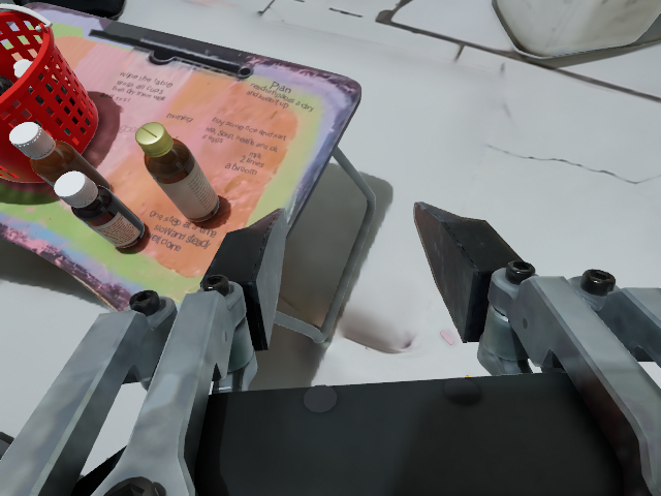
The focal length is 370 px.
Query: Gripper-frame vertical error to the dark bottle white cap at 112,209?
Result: The TCP, moving up or down in the gripper's frame to center on the dark bottle white cap at 112,209, needs to go 10 cm down.
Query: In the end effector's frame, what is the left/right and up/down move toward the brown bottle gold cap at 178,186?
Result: It's 17 cm to the left and 8 cm down.
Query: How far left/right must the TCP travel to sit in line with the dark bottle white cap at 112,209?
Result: Should be 24 cm to the left.
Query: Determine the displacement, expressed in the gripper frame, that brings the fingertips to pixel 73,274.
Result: Using the gripper's own axes, the move from the fingertips to pixel 73,274 is 31 cm to the left, 19 cm down and 25 cm forward.
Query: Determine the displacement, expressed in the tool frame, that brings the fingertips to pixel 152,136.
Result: Using the gripper's own axes, the move from the fingertips to pixel 152,136 is 17 cm to the left, 2 cm down and 23 cm forward.
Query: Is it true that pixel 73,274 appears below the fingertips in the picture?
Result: Yes.
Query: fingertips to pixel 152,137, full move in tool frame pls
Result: The hand-frame displacement from the fingertips to pixel 152,137 is 17 cm to the left, 2 cm down and 23 cm forward.
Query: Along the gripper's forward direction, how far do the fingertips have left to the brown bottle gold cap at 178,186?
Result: 25 cm from the fingertips.
